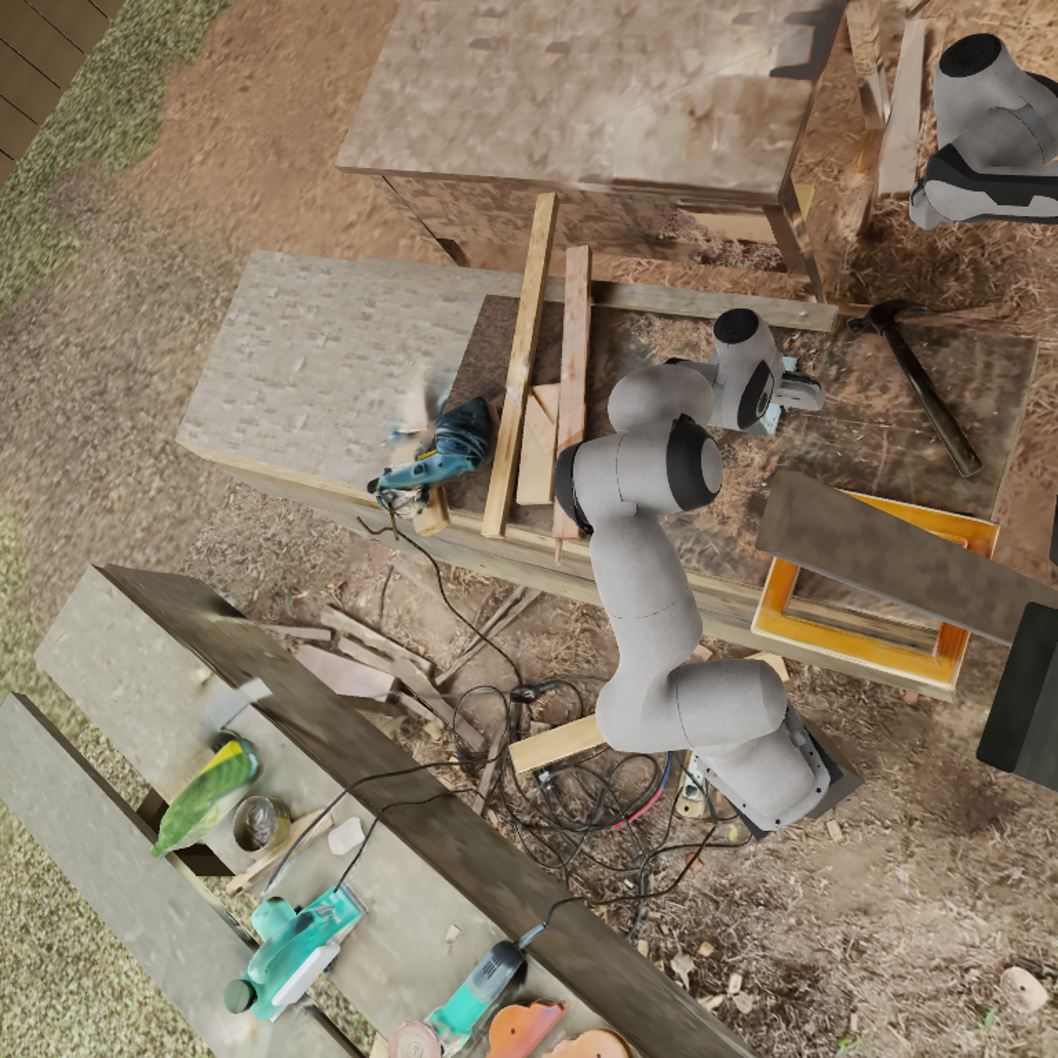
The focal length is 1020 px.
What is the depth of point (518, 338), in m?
2.033
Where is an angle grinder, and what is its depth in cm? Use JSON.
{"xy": [485, 989], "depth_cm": 171.5}
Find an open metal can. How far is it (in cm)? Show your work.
Location: (263, 824)
Endpoints: (261, 796), (261, 851)
Size in the image = 851 − 796 = 55 px
Real size ≈ 10.5 cm
Distance = focal length × real size / size in the image = 1020 × 10.5 / 55 = 194.7 cm
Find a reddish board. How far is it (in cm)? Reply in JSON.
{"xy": [577, 396], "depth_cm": 194.6}
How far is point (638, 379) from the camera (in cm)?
129.8
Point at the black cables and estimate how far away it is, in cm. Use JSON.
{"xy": [547, 780], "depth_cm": 262.7}
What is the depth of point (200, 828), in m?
2.039
